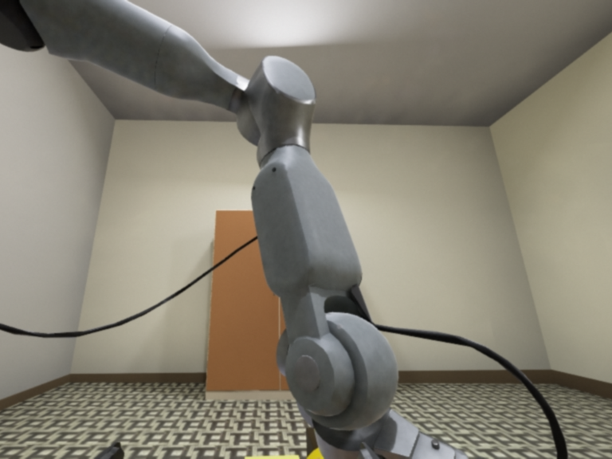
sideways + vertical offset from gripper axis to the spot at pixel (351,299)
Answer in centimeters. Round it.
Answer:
right 10 cm, up 2 cm
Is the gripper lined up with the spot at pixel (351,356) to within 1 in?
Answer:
no
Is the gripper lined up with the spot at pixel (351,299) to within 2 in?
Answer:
no
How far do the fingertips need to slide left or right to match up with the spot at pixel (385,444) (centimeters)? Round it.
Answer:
right 11 cm
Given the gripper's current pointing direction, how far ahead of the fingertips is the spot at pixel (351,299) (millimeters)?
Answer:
around 149 mm
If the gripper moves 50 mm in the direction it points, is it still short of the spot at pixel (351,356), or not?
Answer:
yes
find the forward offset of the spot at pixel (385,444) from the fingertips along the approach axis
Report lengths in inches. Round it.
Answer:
around 4 in
